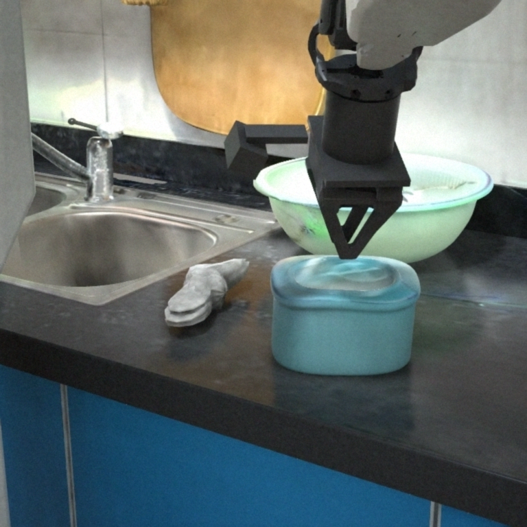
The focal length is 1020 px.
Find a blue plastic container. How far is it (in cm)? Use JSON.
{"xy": [332, 306], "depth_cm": 86.5}
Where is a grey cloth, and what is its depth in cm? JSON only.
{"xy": [198, 284], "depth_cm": 101.3}
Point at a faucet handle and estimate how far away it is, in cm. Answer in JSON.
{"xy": [105, 128], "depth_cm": 145.6}
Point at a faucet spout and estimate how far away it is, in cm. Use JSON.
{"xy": [39, 144], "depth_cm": 144.6}
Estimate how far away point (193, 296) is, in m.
0.998
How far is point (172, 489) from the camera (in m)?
0.962
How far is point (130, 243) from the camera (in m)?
1.446
